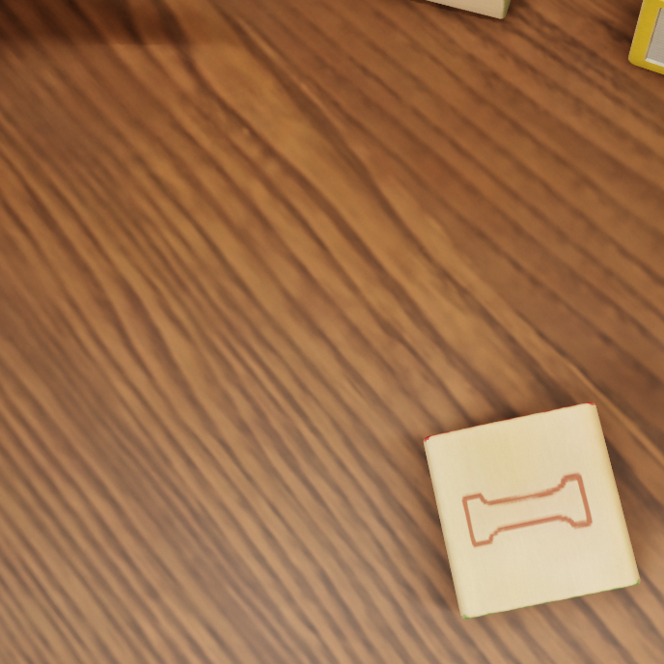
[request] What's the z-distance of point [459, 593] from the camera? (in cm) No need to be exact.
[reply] Approximately 20 centimetres.
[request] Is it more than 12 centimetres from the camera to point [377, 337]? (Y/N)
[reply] Y.
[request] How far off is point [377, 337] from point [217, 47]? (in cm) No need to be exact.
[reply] Approximately 7 centimetres.
